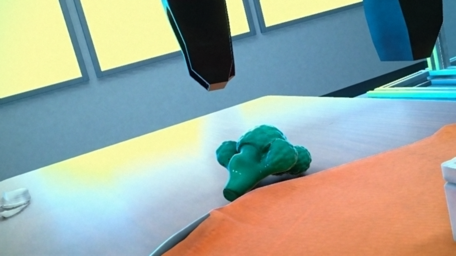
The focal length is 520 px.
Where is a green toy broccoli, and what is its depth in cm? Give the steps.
Location: (244, 170)
Endpoints: (248, 129), (267, 176)
Span in the image = √((267 − 248)² + (176 − 129)²) = 51 px
Real span ≈ 2.9 cm
Depth = focal length × real span / span in the image = 520 × 2.9 / 51 = 29.6 cm
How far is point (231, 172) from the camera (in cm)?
29.4
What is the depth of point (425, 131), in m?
0.337
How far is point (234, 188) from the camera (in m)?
0.286
